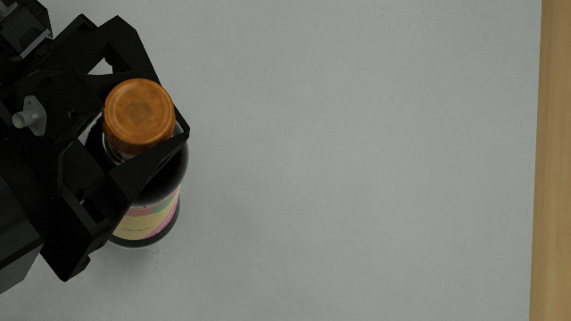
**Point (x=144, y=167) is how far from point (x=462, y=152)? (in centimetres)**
40.7

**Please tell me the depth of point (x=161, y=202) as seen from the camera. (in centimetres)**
82.2

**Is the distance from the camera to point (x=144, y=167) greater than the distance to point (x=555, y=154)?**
No

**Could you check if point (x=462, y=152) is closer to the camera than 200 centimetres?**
Yes

